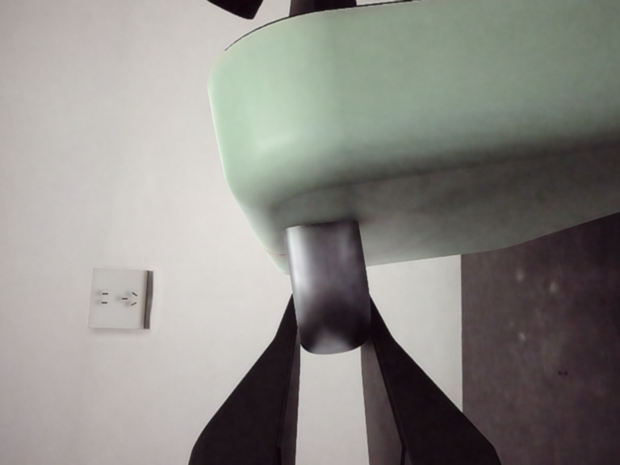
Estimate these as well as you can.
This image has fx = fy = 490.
Depth estimate for the spot at pixel [284, 136], please. I need it in millimetres. Format: JSON
=> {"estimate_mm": 94}
How far is the spot at pixel [571, 225] away from the spot at pixel [178, 267]? I need it in millimetres. Format: JSON
=> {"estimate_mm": 571}
Distance from camera to the spot at pixel [571, 225]: does it exceed 600mm? Format: JSON
=> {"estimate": false}
Camera-to-spot at pixel [9, 64] range? I need it in millimetres. Format: JSON
=> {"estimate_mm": 767}
Please give distance of the spot at pixel [284, 136] from the spot at pixel [29, 142]. I need it in millimetres. Format: JSON
=> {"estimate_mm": 782}
